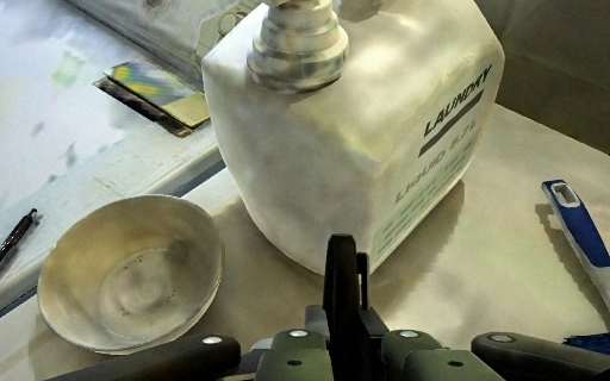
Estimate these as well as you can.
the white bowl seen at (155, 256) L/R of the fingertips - left
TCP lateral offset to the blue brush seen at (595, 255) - 237 millimetres to the right
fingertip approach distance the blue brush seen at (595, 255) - 233 millimetres
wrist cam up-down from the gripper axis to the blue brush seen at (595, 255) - 3 millimetres up
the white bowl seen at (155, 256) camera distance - 397 millimetres
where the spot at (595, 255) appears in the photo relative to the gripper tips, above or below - above
